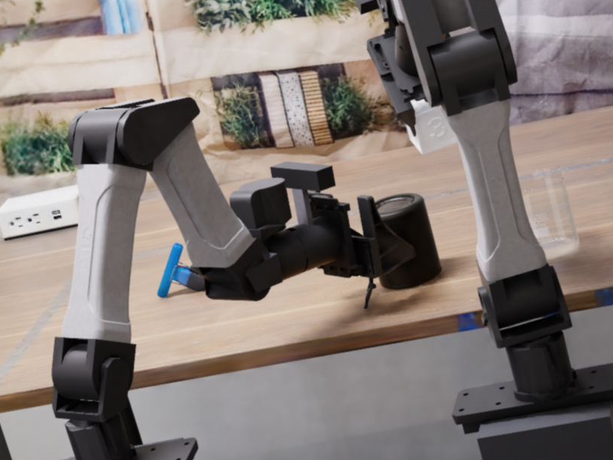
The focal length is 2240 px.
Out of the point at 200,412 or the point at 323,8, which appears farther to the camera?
the point at 200,412

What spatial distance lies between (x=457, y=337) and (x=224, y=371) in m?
1.595

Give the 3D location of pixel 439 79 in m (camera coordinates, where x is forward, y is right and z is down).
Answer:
(2.214, 0.131, -0.148)

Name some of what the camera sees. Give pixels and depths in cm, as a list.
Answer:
- blue bag clip (178, 273): 301.2 cm
- white power adapter box (56, 217): 347.5 cm

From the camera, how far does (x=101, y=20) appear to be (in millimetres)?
3411

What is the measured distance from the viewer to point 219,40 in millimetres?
3391

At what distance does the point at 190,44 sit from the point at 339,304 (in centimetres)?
72.0

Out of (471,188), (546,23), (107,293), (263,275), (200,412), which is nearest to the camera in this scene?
(471,188)

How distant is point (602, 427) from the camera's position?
7.524 feet

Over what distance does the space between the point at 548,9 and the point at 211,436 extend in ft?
4.885

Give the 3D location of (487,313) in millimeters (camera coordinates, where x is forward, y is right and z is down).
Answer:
(2333, 189, 87)

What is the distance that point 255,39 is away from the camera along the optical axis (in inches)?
133.02

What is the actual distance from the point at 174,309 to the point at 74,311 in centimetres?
51.3

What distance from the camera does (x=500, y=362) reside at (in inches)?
169.71

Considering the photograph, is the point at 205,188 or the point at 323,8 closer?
the point at 205,188

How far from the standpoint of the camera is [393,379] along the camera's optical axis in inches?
171.66

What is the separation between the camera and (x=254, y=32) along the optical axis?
3374 mm

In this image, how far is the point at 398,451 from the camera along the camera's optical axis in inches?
173.46
